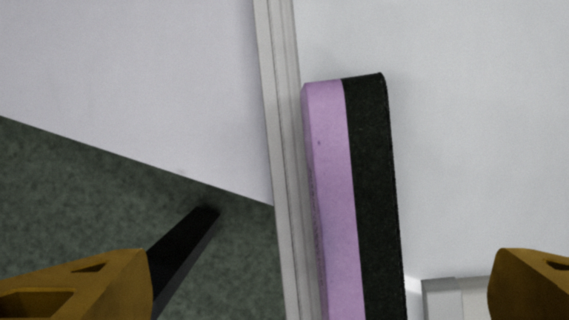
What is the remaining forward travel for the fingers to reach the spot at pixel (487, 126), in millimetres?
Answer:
Approx. 116 millimetres.
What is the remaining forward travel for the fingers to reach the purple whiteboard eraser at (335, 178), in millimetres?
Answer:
Approx. 65 millimetres.
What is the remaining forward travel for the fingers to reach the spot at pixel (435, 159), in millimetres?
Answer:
Approx. 110 millimetres.
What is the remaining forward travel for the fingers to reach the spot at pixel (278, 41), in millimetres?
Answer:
Approx. 131 millimetres.
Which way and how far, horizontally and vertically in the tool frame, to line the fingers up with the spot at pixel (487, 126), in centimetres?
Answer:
8.0 centimetres to the right / 2.6 centimetres down.
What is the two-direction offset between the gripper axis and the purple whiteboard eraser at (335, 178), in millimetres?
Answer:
10 millimetres to the right / 20 millimetres down.
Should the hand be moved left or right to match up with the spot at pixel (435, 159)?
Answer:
Right.
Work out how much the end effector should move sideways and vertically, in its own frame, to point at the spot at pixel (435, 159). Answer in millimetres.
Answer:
58 millimetres to the right / 39 millimetres down.
